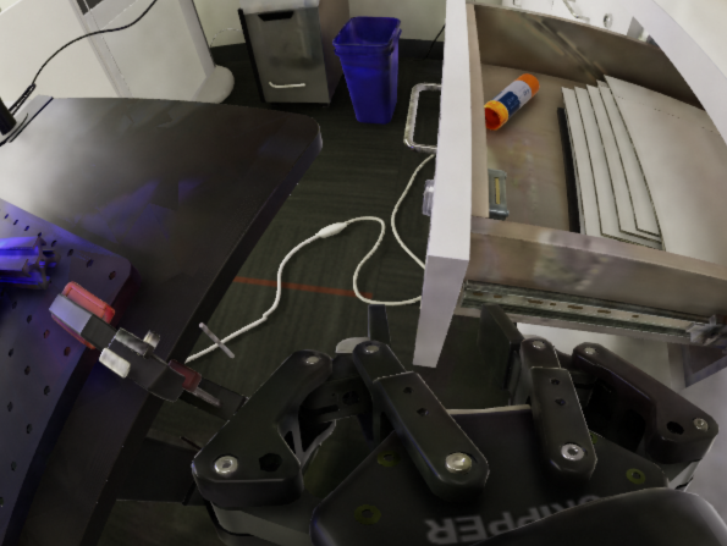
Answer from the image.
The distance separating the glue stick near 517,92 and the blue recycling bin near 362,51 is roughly 95.1 centimeters.
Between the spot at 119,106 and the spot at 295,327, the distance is 79.8 centimeters.
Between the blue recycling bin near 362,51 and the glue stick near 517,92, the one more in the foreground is the glue stick.
